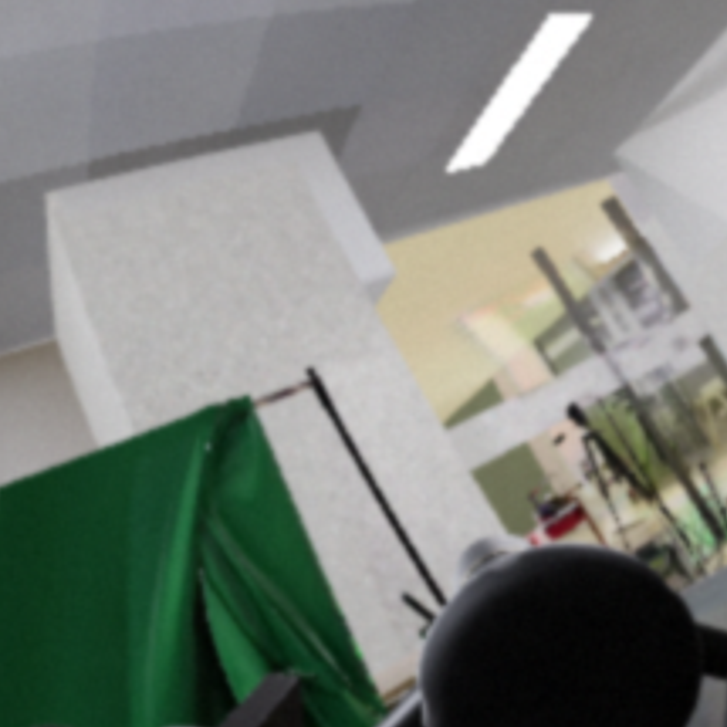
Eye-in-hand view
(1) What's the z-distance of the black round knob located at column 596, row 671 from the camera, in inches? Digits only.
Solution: 6.8
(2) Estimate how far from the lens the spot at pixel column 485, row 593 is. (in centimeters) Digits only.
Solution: 17.7
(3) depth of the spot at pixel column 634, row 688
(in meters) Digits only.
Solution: 0.172
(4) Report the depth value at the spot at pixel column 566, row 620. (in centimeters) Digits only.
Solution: 17.3
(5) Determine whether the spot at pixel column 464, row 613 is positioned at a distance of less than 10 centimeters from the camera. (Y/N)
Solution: N
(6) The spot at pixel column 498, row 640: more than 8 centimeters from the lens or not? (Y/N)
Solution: Y
